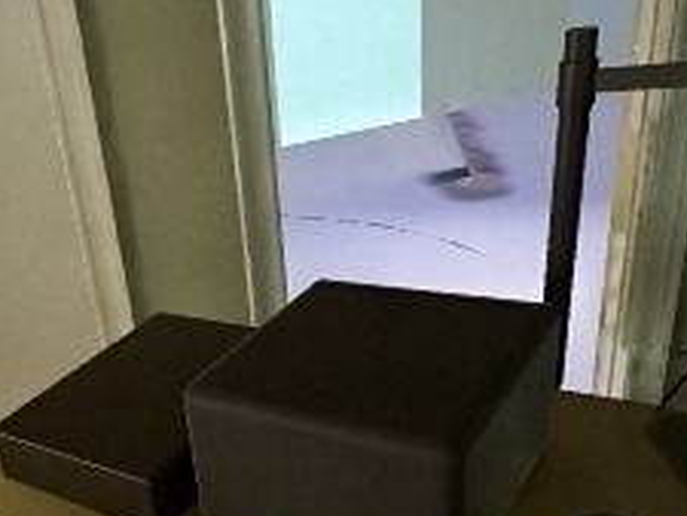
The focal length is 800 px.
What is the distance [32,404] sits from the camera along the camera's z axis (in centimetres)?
109.0

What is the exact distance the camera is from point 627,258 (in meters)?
2.216

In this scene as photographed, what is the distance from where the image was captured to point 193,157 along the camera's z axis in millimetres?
1726

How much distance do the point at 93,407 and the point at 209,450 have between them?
0.825 ft

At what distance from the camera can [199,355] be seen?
1.213 m

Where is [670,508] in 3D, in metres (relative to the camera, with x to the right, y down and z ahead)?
(0.347, 0.288, 1.015)

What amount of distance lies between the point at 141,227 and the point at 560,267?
2.909 feet

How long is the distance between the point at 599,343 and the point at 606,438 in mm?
1258

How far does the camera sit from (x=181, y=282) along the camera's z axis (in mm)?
1804

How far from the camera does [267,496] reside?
904mm

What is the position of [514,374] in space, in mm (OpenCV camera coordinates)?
(166, 127, 924)

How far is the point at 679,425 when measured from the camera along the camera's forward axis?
117.2 centimetres

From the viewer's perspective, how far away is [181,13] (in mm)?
1631

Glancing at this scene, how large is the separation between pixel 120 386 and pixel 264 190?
2.460 ft

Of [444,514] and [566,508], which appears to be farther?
[566,508]

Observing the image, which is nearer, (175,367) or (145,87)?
(175,367)

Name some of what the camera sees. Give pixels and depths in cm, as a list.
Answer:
- black box (306, 404): 86.1 cm
